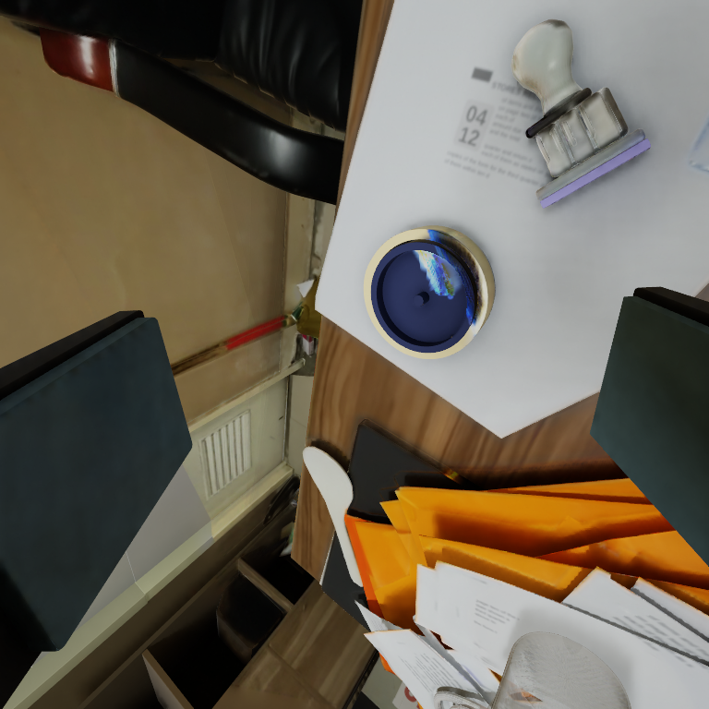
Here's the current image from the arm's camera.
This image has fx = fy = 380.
| the white utensil @ (329, 475) observed depth (m) | 0.41 |
| range to the hand stamp @ (579, 149) (m) | 0.17 |
| est. distance the surface at (459, 48) to the white utensil @ (329, 475) (m) | 0.37 |
| the surface at (429, 38) range from camera (m) | 0.21 |
